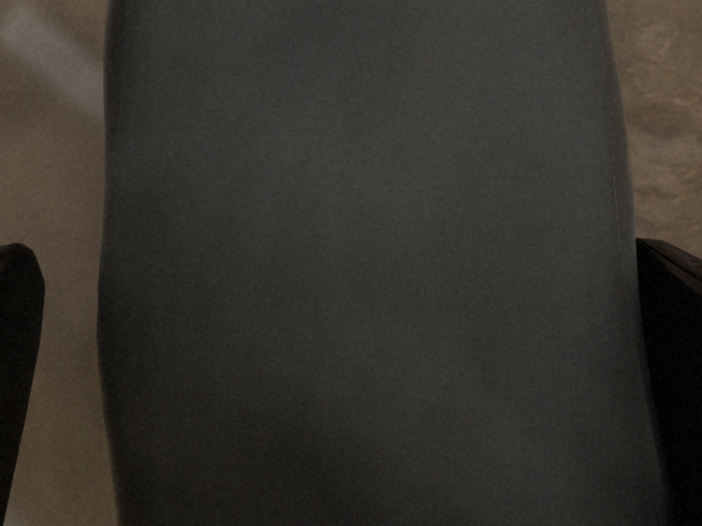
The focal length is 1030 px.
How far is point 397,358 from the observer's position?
0.122 metres

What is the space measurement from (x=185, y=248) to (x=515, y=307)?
41mm

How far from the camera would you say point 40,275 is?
0.149 metres

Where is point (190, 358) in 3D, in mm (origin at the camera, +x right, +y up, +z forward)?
(-20, -12, 125)

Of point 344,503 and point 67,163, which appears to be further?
point 67,163

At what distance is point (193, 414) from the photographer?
0.124 m

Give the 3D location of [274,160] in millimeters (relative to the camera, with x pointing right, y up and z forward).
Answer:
(-10, 13, 131)

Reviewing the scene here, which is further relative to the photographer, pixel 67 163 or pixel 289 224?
pixel 67 163

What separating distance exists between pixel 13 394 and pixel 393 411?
54mm

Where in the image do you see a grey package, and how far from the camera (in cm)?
[297,208], 12.9 cm

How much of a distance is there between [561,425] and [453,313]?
18mm

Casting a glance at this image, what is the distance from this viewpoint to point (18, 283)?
5.49 inches

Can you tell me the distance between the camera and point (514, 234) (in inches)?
4.97

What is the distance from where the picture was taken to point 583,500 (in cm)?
11.7

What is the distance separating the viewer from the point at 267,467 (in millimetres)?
121

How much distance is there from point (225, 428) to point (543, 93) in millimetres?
58

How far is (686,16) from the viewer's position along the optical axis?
267mm
